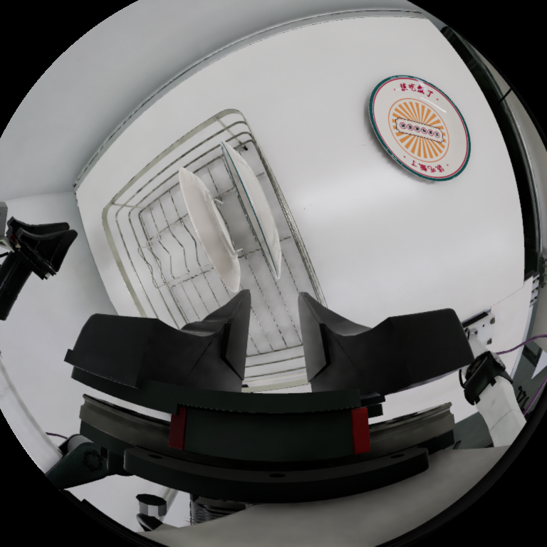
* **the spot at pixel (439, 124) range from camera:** 22.4 cm
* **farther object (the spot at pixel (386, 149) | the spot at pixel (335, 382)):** the spot at pixel (386, 149)
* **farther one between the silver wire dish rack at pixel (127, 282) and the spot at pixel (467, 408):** the spot at pixel (467, 408)
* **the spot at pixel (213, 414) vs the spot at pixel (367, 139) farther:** the spot at pixel (367, 139)
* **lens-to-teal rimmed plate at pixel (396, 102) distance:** 23.2 cm
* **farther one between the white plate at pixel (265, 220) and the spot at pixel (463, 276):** the spot at pixel (463, 276)
